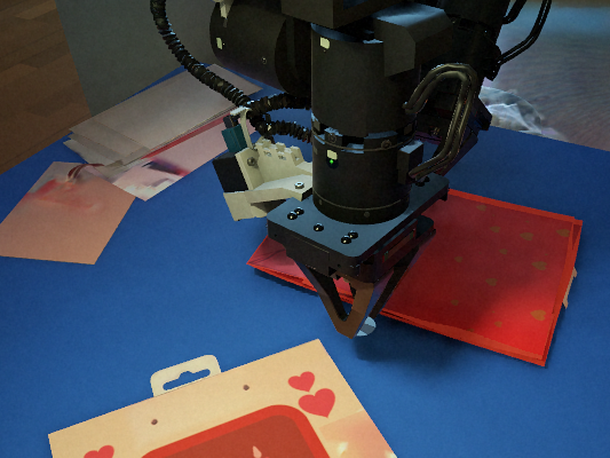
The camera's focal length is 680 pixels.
Tell me how far it is between point (x=232, y=404) and the off-white rectangular card located at (x=155, y=117). Give it in millimeters. Tell me briefly.
=> It's about 412 millimeters.
Estimate the distance that separates point (x=470, y=355) and point (x=197, y=312). Give it in millimeters. Tell me briefly.
=> I get 205 millimeters.
What's the depth of the off-white rectangular card located at (x=155, y=117) in this frame? Give it in millimeters. Tell me briefly.
=> I'd say 761 millimeters.
the depth at point (x=470, y=355)? Give it in millimeters. Tell me briefly.
=> 481 millimeters, roughly.
